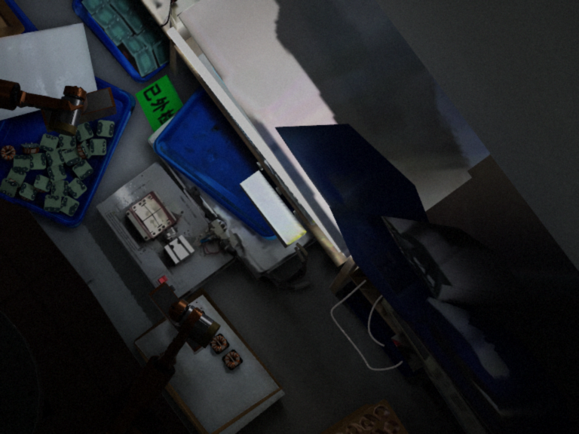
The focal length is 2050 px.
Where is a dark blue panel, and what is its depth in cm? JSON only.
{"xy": [368, 189], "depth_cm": 397.9}
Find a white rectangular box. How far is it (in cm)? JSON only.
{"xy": [255, 187], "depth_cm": 420.9}
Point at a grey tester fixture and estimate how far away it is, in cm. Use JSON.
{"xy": [169, 232], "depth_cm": 446.3}
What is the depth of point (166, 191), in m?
4.479
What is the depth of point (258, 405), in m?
4.421
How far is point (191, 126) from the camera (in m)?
4.503
